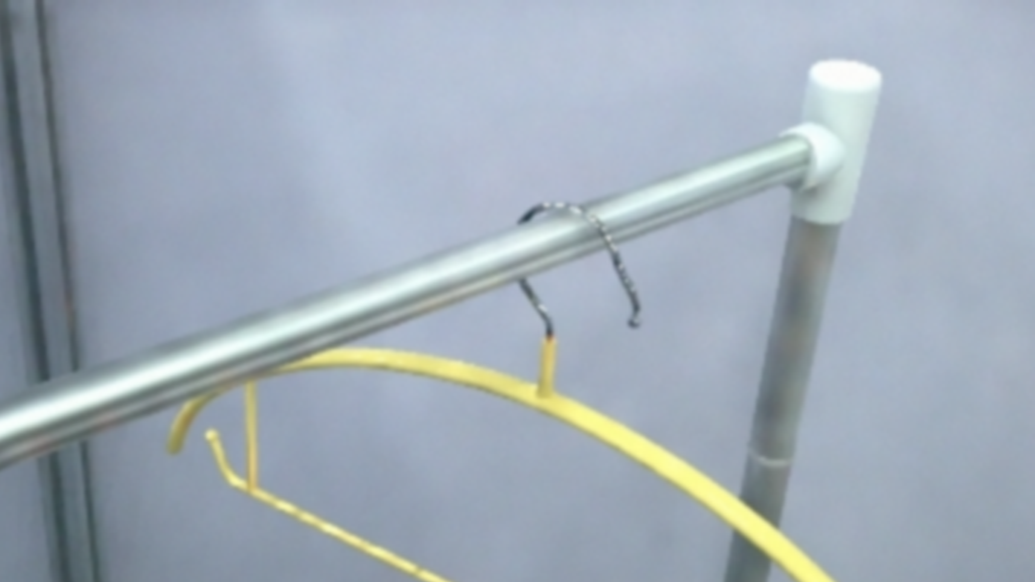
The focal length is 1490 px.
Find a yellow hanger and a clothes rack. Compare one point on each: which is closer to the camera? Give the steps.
Yellow hanger: pixel (687, 481), depth ≈ 55.0 cm
Clothes rack: pixel (13, 426), depth ≈ 40.1 cm
Comparison: 40.1 < 55.0
Closer to the camera: clothes rack
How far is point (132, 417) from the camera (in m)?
0.427
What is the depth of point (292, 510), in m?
0.694
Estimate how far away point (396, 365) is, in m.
0.610
